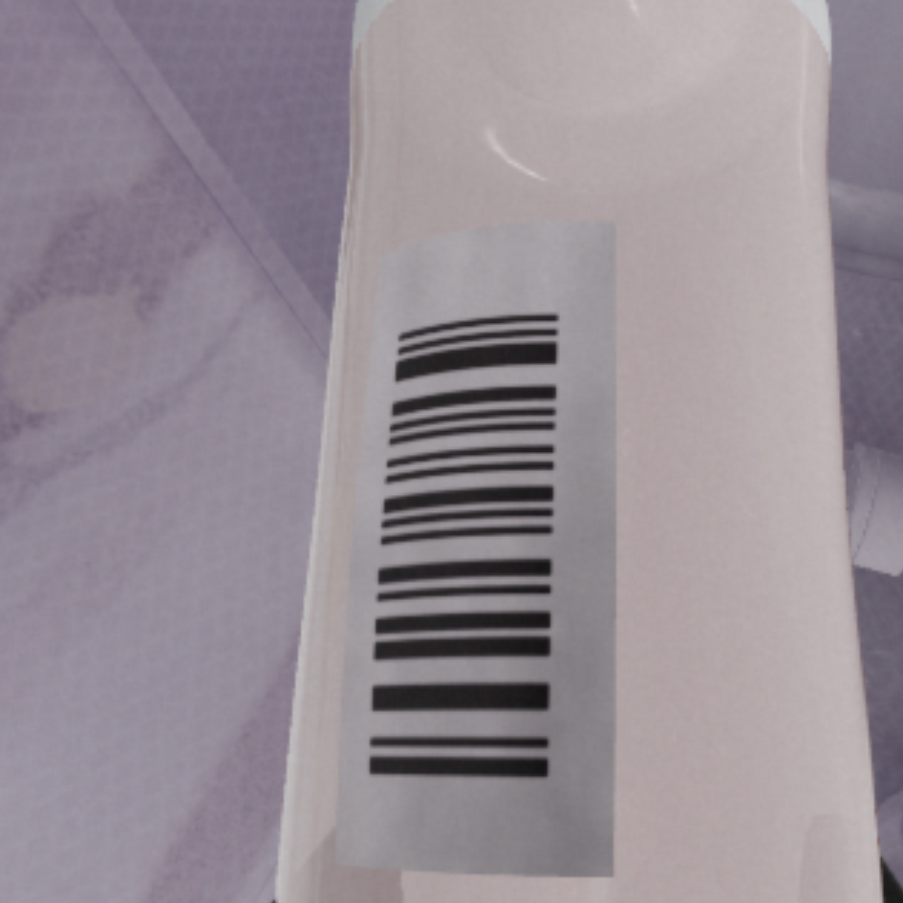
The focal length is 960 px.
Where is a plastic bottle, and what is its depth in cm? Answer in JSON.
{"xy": [660, 534], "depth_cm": 7.2}
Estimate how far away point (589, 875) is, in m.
0.06
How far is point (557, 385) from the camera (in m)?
0.08
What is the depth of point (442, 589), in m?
0.07
